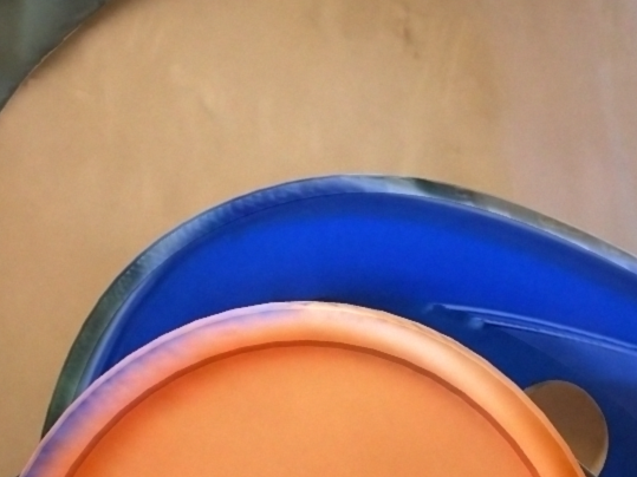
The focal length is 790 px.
Query: How far from the camera would you say point <636, 449> is (inches)? Number only.
Result: 12.2
Query: Where along the depth axis is point <95, 405>, counting from the camera (inches)? Number only.
Result: 3.2
Query: What's the distance from my viewpoint to point <186, 285> (inches)? Number only.
Result: 9.8
Query: Pick the farther one: point <558, 452> or point <286, 269>.
Result: point <286, 269>
Query: If I'm looking through this camera, how far away is point <426, 352> (inches)? Number only.
Result: 3.2
Query: How far away does point <396, 322> sit from the point where this was shot (inches)? Number only.
Result: 3.3
Query: How far is point <558, 452> from point <186, 285> (inches)? Number only.
Result: 7.2
